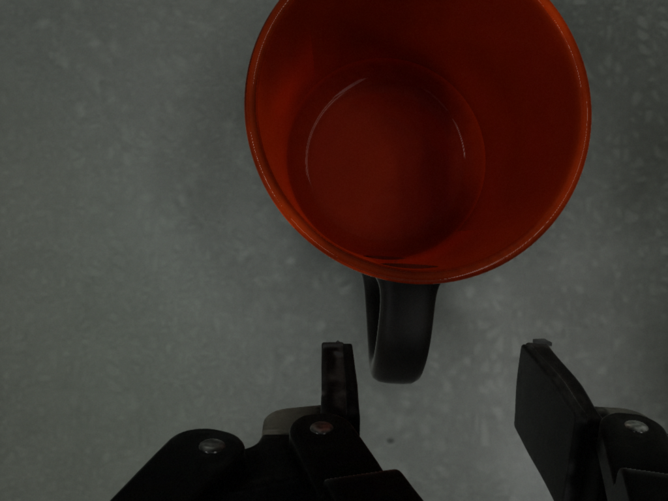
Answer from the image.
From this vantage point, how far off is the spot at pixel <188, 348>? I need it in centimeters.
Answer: approximately 24.3 cm
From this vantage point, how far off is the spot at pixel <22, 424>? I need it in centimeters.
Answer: approximately 23.9 cm
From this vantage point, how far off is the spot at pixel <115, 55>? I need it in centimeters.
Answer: approximately 24.6 cm
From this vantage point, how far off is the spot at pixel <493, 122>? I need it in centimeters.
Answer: approximately 22.2 cm
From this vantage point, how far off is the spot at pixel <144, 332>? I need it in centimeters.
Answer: approximately 24.2 cm
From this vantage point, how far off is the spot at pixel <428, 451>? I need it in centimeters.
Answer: approximately 24.5 cm
